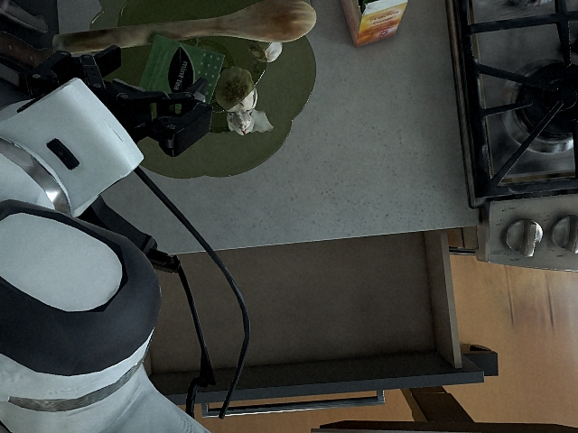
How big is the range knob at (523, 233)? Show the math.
True size ≈ 5.4 cm
Opposite edges: (515, 250), (531, 219)
Apparent size = √((531 − 515)² + (250 − 219)²) = 35 px
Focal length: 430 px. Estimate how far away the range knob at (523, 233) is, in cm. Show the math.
Distance from the camera = focal length × true size ÷ apparent size = 430 × 5.4 ÷ 35 = 66.3 cm
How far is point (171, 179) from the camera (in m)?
0.720
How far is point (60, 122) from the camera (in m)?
0.252
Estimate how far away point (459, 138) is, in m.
0.694
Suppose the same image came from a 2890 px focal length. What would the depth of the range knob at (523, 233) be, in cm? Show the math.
Distance from the camera = focal length × true size ÷ apparent size = 2890 × 5.4 ÷ 35 = 445.9 cm
